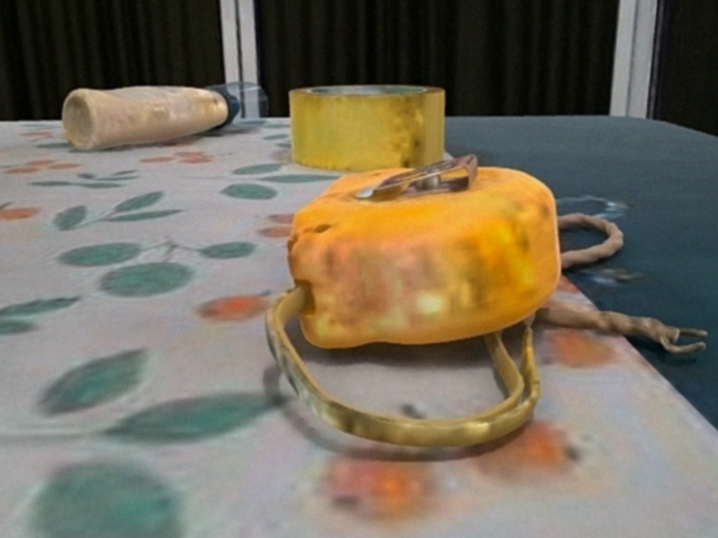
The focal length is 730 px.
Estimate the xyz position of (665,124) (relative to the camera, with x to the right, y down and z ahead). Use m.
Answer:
(0.279, -0.131, 0.652)

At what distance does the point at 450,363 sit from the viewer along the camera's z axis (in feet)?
0.59

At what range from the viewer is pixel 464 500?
0.13 metres

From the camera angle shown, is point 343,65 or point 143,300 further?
point 343,65

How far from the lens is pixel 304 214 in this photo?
18.4 centimetres

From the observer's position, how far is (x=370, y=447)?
144 millimetres

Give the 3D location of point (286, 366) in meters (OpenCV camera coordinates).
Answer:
(-0.015, 0.020, 0.150)

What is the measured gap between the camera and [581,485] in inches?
5.12

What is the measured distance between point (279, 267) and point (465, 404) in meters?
0.11

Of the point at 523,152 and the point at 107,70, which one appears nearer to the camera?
the point at 523,152

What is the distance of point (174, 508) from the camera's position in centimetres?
12.7

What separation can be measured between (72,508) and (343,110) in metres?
0.33

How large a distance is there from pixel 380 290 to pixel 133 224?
7.21 inches

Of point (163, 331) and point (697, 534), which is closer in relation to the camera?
point (697, 534)

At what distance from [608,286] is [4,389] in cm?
17.9

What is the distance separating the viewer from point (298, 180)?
41.0cm

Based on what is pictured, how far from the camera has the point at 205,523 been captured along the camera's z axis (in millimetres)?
122
